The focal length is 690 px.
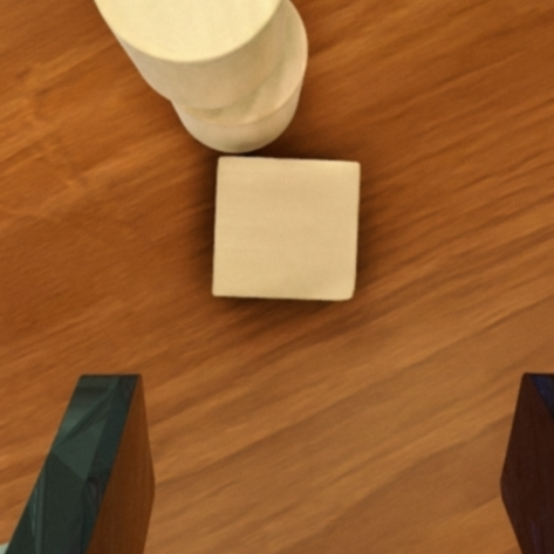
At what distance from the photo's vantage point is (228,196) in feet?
0.47

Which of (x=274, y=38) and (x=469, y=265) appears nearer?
(x=274, y=38)

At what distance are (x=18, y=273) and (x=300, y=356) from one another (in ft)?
0.22

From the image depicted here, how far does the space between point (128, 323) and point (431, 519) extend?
0.08 metres

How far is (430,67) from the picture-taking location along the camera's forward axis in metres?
0.16

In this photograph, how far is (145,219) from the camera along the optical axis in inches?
6.24

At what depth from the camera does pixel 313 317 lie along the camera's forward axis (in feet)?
0.52

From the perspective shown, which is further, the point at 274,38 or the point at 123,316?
the point at 123,316

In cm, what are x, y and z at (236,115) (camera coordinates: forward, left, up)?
(12.8, 0.8, 3.0)

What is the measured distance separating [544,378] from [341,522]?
0.09 meters

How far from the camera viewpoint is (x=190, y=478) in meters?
0.16

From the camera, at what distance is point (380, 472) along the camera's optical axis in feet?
0.53

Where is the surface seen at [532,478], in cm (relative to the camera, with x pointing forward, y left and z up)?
(8.4, -3.1, -2.4)

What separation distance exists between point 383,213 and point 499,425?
0.184 feet

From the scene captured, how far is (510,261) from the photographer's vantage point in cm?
16.0

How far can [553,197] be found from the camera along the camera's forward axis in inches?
6.30
